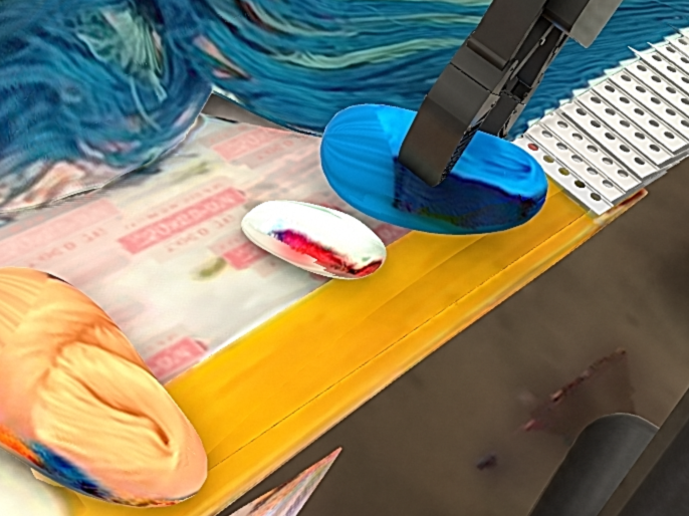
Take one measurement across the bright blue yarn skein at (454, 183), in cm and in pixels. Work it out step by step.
True size: about 12.6 cm
Opposite edges: (321, 143), (541, 209)
Size in pixels = sqrt((541 - 321)^2 + (209 - 143)^2) = 230 px
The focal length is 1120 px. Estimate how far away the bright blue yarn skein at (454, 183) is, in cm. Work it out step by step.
Distance = focal length * true size / size in pixels = 1120 * 12.6 / 230 = 61.4 cm
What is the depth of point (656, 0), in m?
0.820
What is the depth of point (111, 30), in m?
0.600
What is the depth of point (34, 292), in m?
0.504
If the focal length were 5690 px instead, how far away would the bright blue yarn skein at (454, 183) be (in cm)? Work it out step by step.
Distance = focal length * true size / size in pixels = 5690 * 12.6 / 230 = 311.7 cm
